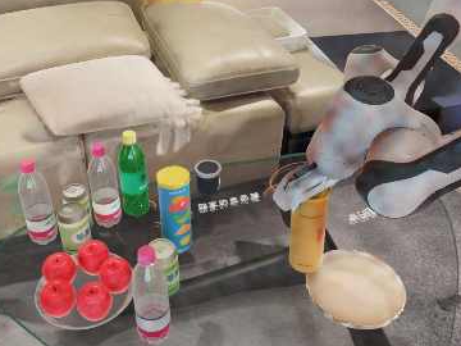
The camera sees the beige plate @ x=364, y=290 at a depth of 107.3 centimeters.
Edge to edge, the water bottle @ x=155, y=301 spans 6.0 centimeters.
